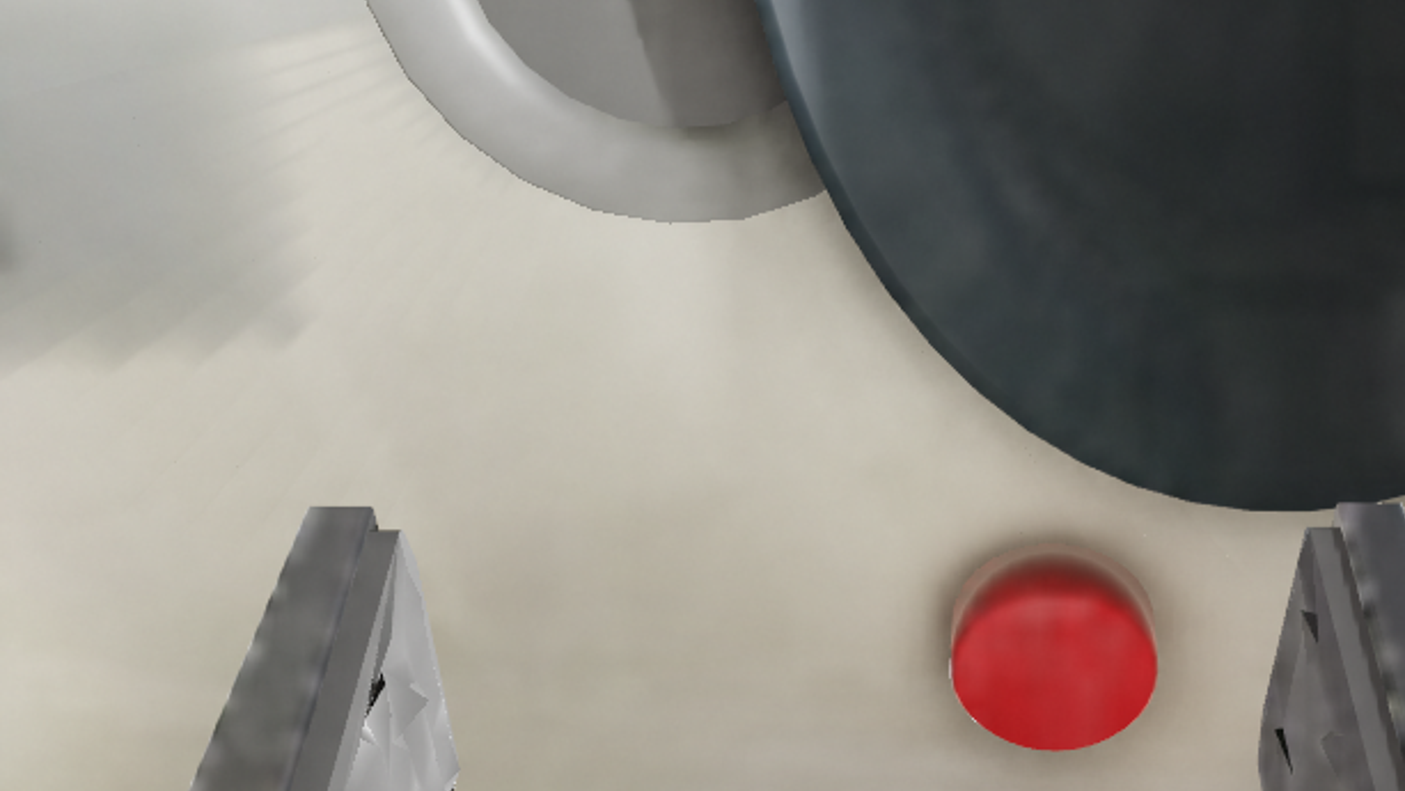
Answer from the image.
Before the grasp: does the red bottle cap fit within a 2 centimeters grip aperture?
(A) No (B) Yes
A

So how far away from us is the red bottle cap in this picture?
(A) 54.4 centimeters (B) 99.4 centimeters (C) 29.8 centimeters (D) 181.5 centimeters
C

